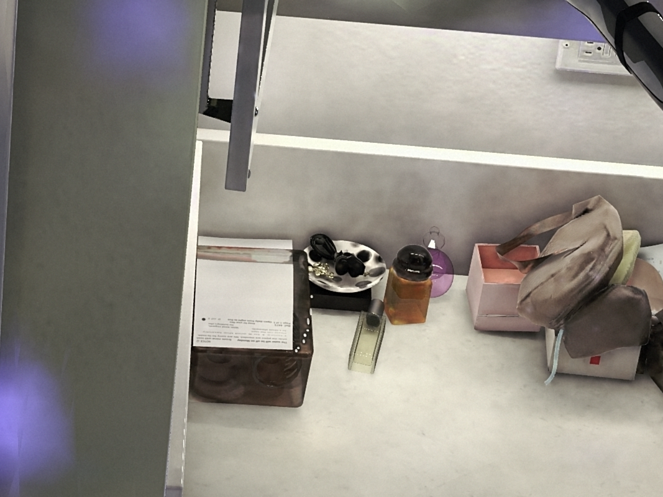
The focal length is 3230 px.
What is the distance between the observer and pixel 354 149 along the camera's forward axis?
11.811 feet

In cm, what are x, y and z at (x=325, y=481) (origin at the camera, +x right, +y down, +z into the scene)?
(-0.6, 24.1, 334.3)

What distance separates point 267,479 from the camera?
10.940ft

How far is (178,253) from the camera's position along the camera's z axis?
2.817 meters

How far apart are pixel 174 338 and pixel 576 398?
2.510 feet

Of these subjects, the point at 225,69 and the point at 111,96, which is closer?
the point at 111,96

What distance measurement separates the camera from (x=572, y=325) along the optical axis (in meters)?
3.471

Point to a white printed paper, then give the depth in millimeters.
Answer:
(246, 304), 3472 millimeters

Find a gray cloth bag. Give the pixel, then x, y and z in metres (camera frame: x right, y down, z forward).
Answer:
(591, 235), at (0.282, -0.014, 3.502)

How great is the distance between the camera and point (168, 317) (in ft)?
9.366

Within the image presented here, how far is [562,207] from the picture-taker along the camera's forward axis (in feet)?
11.933

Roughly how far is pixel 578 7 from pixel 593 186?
889mm

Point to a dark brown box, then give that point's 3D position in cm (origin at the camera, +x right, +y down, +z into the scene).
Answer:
(271,377), at (-6.3, 13.6, 341.6)

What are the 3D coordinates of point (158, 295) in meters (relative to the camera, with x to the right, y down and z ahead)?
(-0.152, 0.041, 2.842)

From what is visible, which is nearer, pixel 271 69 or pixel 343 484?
pixel 343 484

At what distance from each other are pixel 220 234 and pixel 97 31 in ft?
3.212

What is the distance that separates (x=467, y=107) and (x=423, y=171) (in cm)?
8.7

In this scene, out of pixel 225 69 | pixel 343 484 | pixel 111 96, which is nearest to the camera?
pixel 111 96

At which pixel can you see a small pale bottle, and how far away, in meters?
[364,333], 3.529 meters

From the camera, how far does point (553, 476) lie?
11.119 feet

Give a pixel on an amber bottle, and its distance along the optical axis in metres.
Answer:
[412, 310], 3.589 metres

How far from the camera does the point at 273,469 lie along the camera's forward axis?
3349 millimetres
